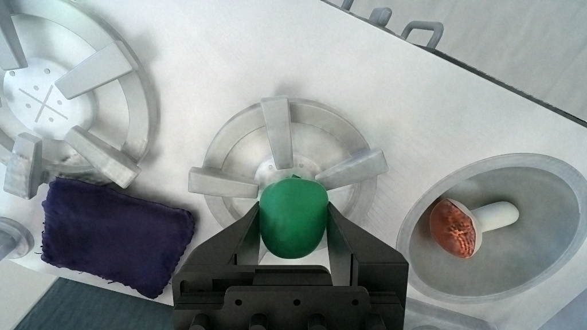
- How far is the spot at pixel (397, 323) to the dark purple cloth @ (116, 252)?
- 23.7 cm
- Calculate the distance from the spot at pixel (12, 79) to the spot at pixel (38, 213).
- 11.4 cm
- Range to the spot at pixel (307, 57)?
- 19.3 cm
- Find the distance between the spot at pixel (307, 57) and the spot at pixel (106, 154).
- 14.4 cm
